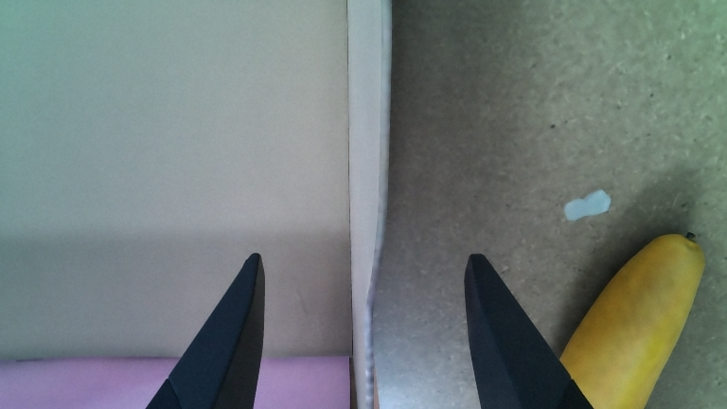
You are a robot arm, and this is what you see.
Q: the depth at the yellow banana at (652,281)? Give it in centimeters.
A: ~21.1 centimeters.
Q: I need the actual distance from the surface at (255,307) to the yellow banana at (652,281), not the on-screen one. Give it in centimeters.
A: ~15.9 centimeters.
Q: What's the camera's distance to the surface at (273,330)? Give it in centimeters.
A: ~24.5 centimeters.
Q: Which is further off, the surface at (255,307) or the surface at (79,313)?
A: The surface at (79,313).
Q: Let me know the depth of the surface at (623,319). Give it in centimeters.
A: ~21.5 centimeters.
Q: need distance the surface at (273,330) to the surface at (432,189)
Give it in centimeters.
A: ~9.0 centimeters.
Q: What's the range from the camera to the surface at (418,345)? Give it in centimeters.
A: ~25.3 centimeters.
